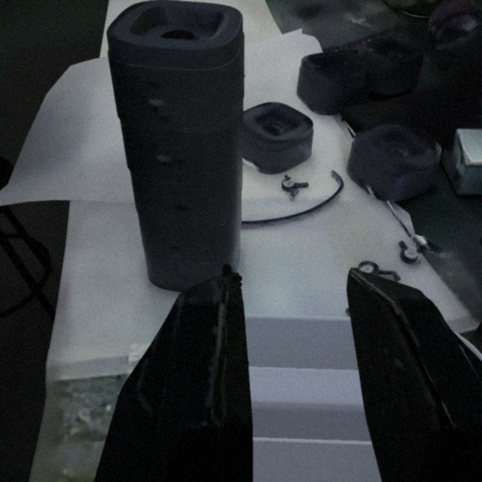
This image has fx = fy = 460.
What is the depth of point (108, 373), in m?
0.343
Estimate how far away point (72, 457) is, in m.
0.300
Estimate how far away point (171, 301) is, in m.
0.391
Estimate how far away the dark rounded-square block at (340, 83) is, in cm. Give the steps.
True size: about 9.6 cm
Edges: (298, 78), (370, 87)
Apparent size = sqrt((370 - 298)^2 + (87 - 78)^2) = 73 px
Distance = focal length * true size / apparent size = 460 * 9.6 / 73 = 60.5 cm
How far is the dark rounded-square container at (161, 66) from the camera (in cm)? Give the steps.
True size: about 8.0 cm
Edges: (109, 66), (244, 67)
Apparent size = sqrt((244 - 109)^2 + (67 - 66)^2) = 135 px
Distance = focal length * true size / apparent size = 460 * 8.0 / 135 = 27.3 cm
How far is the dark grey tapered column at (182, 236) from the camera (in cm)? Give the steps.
True size: about 8.1 cm
Edges: (142, 244), (240, 226)
Apparent size = sqrt((240 - 142)^2 + (244 - 226)^2) = 100 px
Distance = focal length * true size / apparent size = 460 * 8.1 / 100 = 37.3 cm
